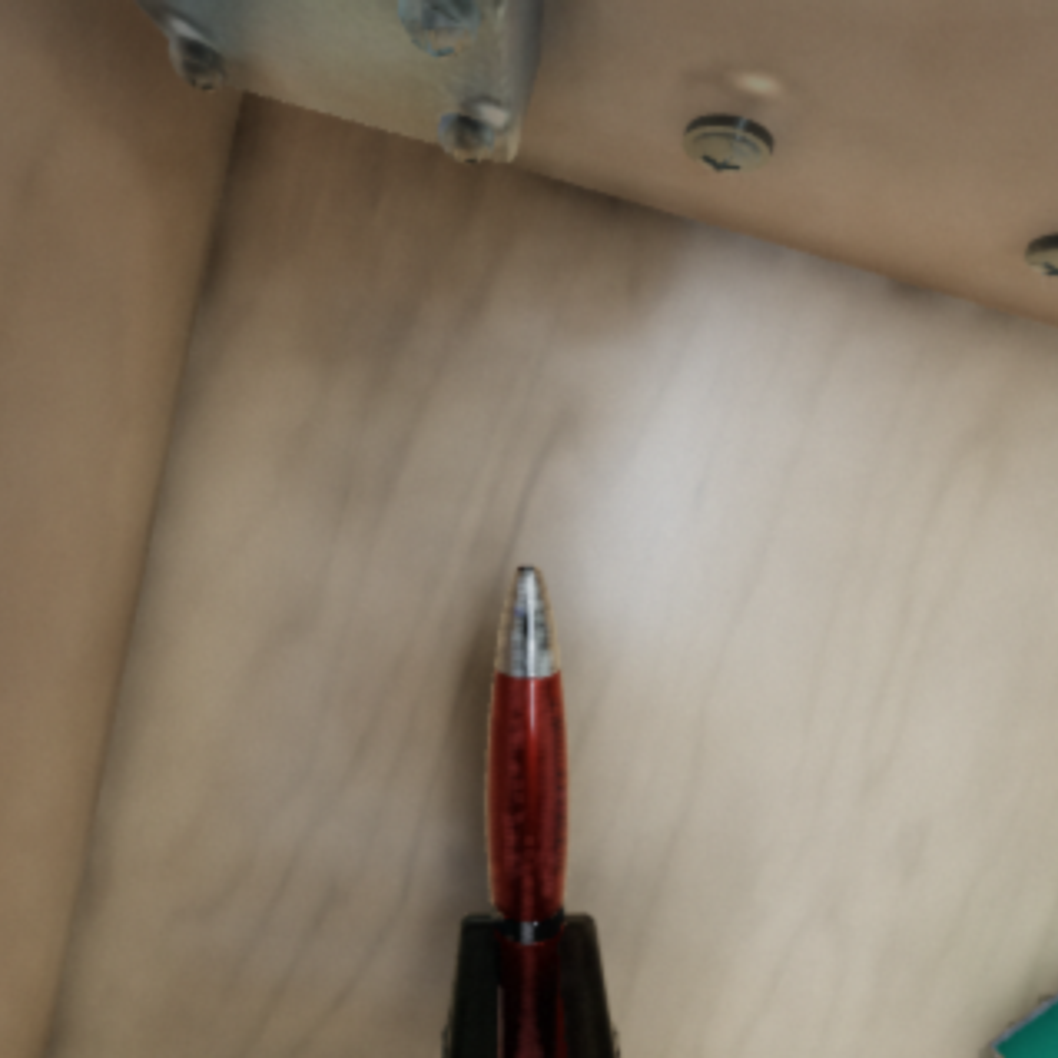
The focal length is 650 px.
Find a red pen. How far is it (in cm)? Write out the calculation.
Location: (542, 887)
Opposite edges: (484, 814), (569, 814)
Size in pixels = 569 - 484 = 85 px
Real size ≈ 1.3 cm
Distance from the camera = focal length * real size / size in pixels = 650 * 1.3 / 85 = 9.9 cm
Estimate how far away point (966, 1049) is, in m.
0.135
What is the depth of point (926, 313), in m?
0.114
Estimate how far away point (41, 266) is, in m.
0.078
